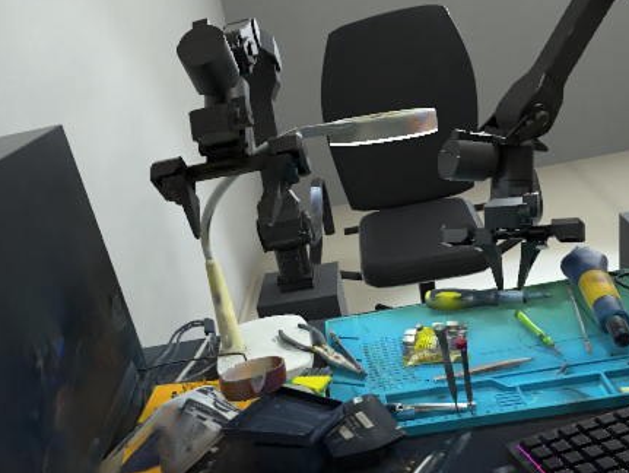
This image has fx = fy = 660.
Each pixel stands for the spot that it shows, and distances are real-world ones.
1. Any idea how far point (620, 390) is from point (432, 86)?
about 1.432 metres
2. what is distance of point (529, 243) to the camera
about 0.941 metres
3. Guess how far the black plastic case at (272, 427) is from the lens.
about 0.716 metres
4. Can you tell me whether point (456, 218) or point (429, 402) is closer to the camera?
point (429, 402)
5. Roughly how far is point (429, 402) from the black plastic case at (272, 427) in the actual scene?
about 0.194 metres
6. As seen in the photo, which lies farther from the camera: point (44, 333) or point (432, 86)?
point (432, 86)
